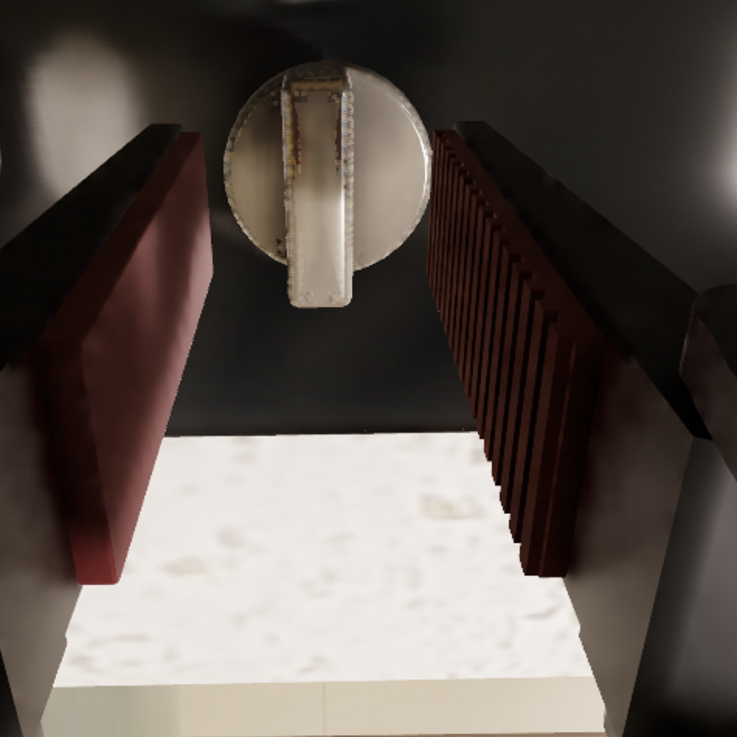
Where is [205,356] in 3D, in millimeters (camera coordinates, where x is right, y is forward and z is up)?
(-41, 208, 3)

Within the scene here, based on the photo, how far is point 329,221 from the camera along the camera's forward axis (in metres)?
0.15

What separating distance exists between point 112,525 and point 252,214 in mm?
109

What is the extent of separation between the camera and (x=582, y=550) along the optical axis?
62mm

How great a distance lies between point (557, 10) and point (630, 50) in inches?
0.72

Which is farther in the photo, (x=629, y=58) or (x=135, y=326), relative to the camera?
(x=629, y=58)

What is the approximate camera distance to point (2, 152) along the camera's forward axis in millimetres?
182

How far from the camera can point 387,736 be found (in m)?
1.44

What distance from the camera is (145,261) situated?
76mm

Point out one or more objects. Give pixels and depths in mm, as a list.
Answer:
- gas hob knob [337, 202]: 146 mm

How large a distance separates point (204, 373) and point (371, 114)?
8.4 centimetres

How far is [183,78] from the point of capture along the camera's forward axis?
178 mm

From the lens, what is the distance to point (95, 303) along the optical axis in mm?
61

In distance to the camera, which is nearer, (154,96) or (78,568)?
(78,568)

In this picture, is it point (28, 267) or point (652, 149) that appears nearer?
point (28, 267)

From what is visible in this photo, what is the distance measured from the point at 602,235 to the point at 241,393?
0.15 m

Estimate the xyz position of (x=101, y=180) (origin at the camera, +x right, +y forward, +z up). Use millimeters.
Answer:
(-29, 88, 20)

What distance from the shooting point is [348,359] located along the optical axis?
0.21 meters
